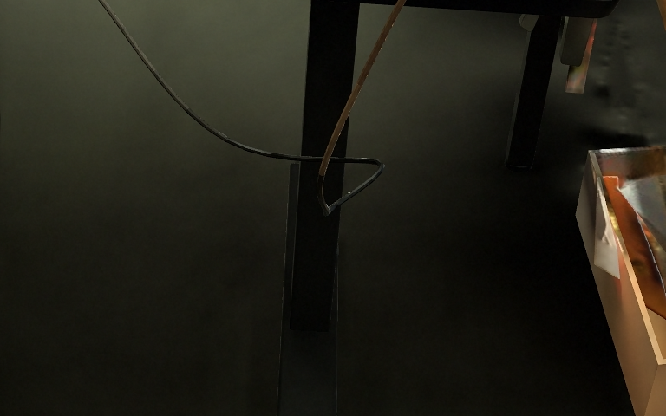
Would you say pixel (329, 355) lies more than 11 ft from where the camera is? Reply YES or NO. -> NO
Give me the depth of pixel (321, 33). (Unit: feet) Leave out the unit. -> 5.0
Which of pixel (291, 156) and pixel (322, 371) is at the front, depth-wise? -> pixel (291, 156)
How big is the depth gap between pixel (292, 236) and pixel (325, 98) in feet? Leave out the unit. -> 1.2
